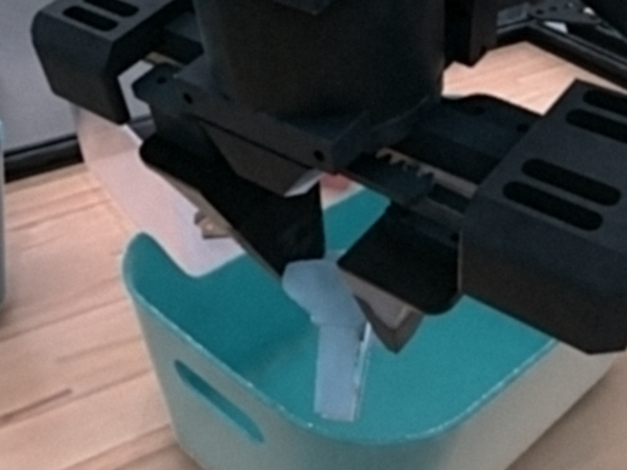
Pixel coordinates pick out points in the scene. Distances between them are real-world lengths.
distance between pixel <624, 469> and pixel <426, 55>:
0.346 m
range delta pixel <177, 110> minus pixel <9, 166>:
-0.441 m
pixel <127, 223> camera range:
0.634 m
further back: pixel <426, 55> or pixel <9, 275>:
pixel <9, 275>
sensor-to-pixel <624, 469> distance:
0.461 m
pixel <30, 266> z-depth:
0.589 m
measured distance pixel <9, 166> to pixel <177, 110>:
0.485 m
